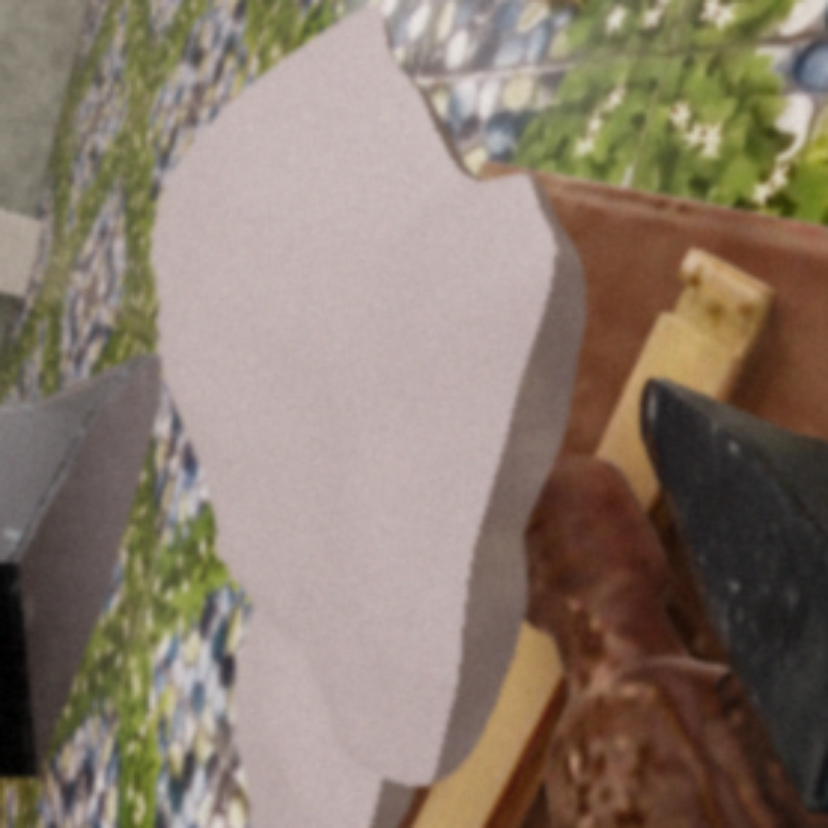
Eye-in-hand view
**Looking at this picture, how long is the flat grey sheet at [323, 281]?**
Roughly 0.122 metres at its longest.

